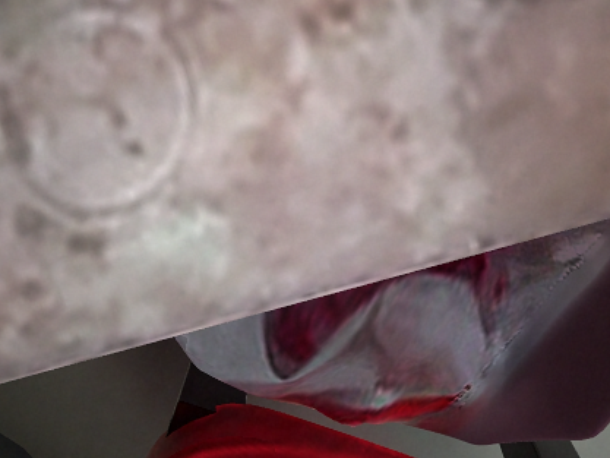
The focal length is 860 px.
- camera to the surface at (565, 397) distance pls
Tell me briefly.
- Roughly 585 mm from the viewpoint.
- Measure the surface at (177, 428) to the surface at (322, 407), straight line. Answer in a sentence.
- It's about 85 mm.
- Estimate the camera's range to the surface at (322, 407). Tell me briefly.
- Approximately 506 mm.
